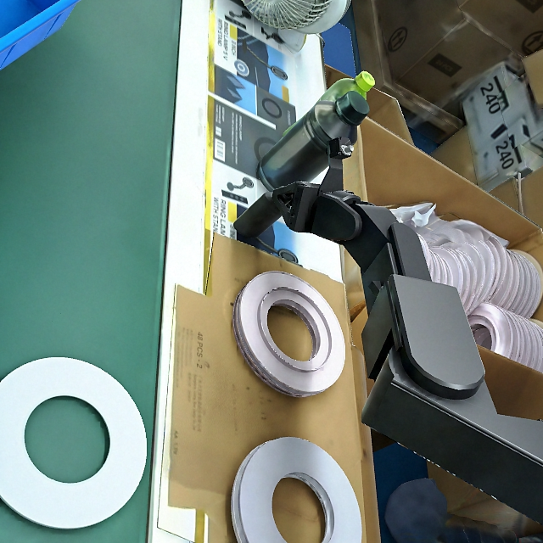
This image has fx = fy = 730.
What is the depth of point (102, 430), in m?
0.866
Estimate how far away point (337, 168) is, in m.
1.019
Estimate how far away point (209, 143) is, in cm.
122.3
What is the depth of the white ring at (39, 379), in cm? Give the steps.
Physical size ≈ 19.5 cm
Edge pixels: (73, 359), (73, 528)
Size in pixels = 528 − 359 = 169 px
Depth = focal length × physical size / size in pixels = 730 × 19.5 / 169 = 84.2 cm
